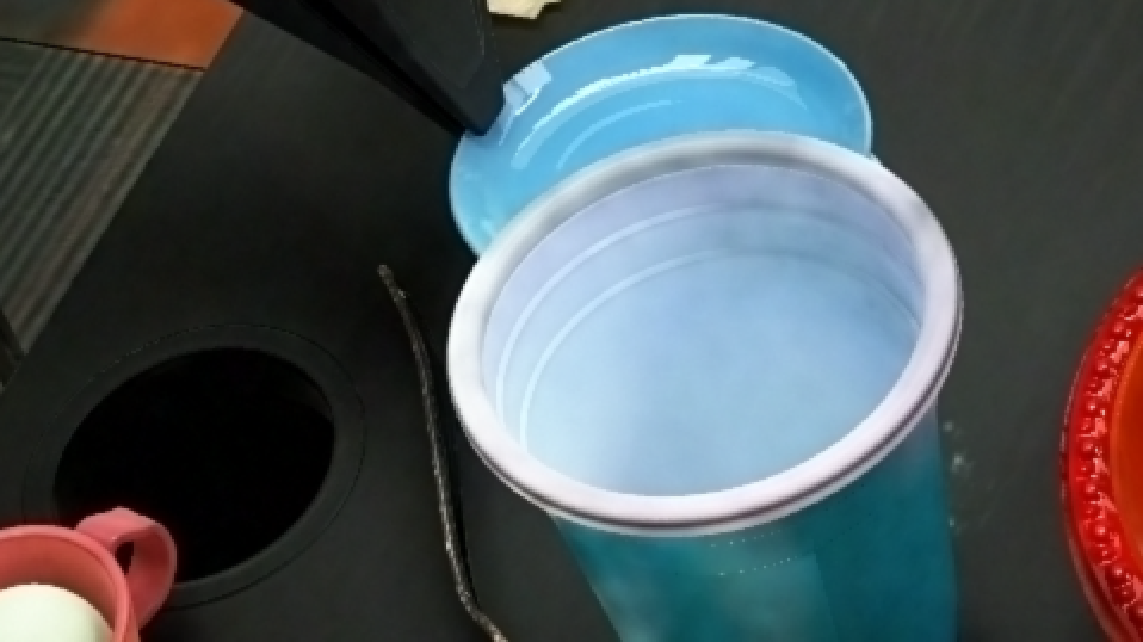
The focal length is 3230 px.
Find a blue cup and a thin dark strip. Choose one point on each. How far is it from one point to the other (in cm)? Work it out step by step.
Blue cup: at (793, 278), depth ≈ 65.9 cm
Thin dark strip: at (442, 442), depth ≈ 75.4 cm
Offset in the image plane ≈ 8.3 cm
Depth offset = 75.4 - 65.9 = 9.5 cm
Straight-line distance = √(offset in the image plane² + depth offset²) = √(8.3² + 9.5²) = 12.6 cm
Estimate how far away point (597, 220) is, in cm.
65.2
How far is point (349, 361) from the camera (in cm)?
79.7
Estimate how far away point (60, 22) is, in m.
2.11
